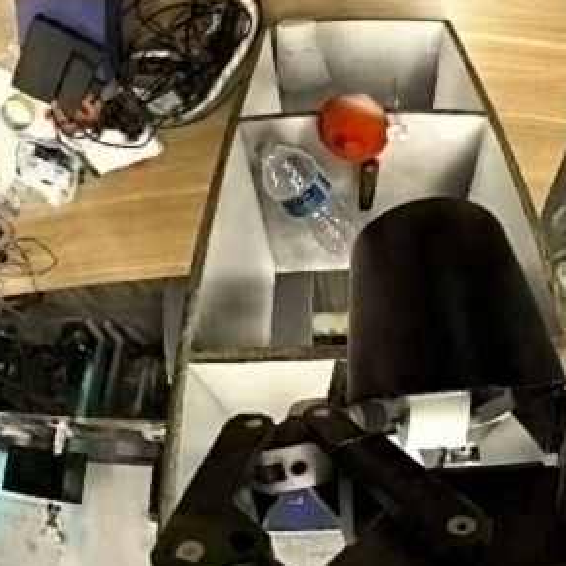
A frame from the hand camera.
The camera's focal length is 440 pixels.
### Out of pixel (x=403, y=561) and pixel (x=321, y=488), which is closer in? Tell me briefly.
Closer: pixel (x=403, y=561)

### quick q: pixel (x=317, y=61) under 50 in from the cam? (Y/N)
Y

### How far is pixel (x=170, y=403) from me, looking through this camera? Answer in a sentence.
It's roughly 12.2 in from the lens.

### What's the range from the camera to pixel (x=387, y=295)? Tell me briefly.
Approximately 4.5 in.

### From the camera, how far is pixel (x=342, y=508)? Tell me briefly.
3.9 in or so.

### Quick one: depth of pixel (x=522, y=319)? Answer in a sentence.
It's about 3.8 in away.

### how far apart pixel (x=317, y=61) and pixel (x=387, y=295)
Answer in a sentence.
I get 25.6 in.

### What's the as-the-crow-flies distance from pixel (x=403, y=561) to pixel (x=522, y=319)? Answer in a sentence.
I get 2.5 in.

